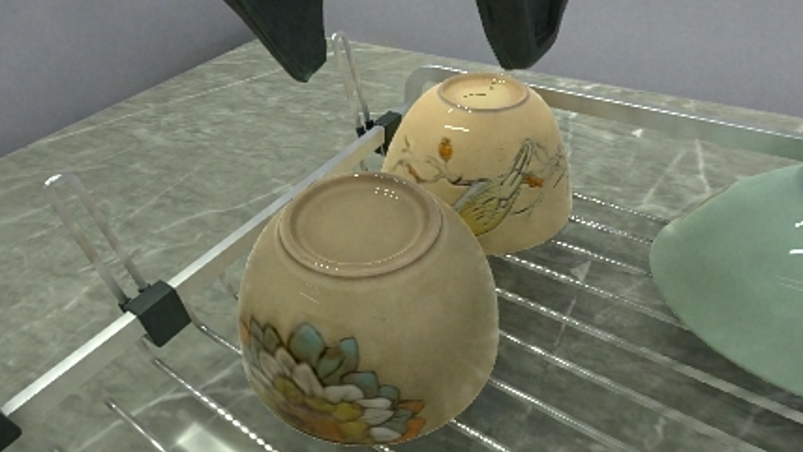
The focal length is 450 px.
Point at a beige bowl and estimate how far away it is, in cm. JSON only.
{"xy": [329, 287], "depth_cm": 14.5}
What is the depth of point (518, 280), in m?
0.280
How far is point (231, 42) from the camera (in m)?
0.666
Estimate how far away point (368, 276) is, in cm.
14.3
